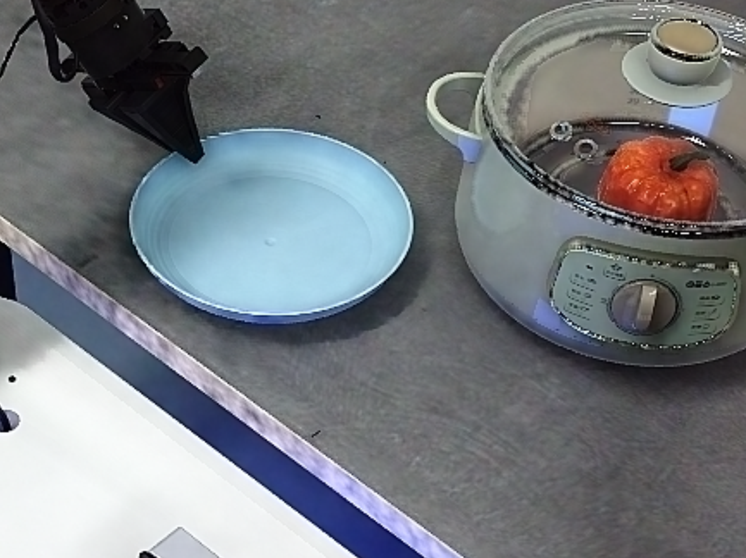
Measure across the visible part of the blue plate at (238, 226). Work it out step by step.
Physical span ≈ 19.8 cm
Opposite edges: (129, 226), (413, 226)
Span in the image = 413 − 129 = 284 px
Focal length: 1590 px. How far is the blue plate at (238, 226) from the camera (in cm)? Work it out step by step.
Distance from the camera = focal length × physical span / span in the image = 1590 × 19.8 / 284 = 110.9 cm
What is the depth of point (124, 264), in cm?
112.2
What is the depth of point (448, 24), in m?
1.32
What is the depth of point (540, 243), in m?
1.01
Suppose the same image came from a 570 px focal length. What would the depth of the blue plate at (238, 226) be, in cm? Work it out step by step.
Distance from the camera = focal length × physical span / span in the image = 570 × 19.8 / 284 = 39.7 cm
